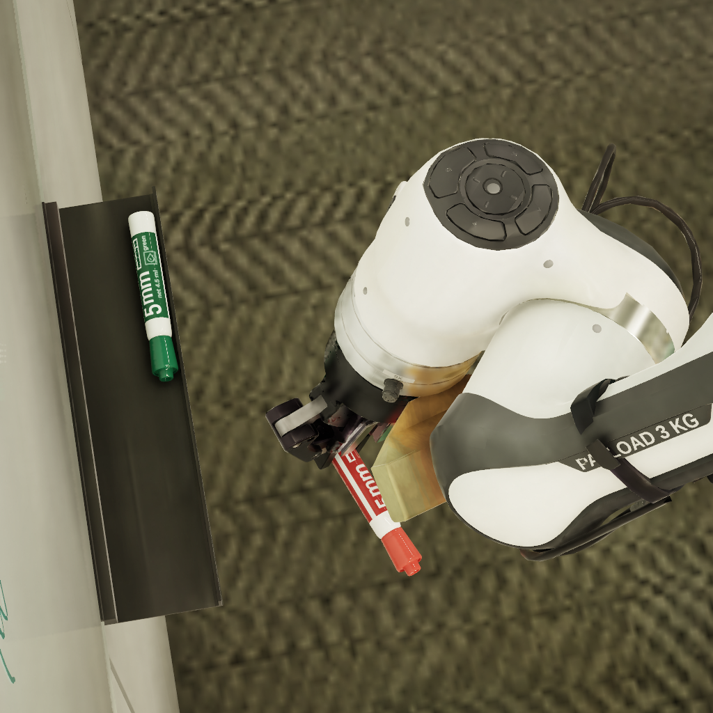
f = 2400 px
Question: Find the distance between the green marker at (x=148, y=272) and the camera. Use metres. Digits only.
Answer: 1.66

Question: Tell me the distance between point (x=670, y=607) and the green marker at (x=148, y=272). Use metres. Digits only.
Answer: 1.02

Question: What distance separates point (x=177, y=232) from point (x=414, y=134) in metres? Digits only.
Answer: 0.29

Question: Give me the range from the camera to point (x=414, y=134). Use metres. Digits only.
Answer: 2.70

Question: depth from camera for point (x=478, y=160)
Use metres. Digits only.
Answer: 1.27

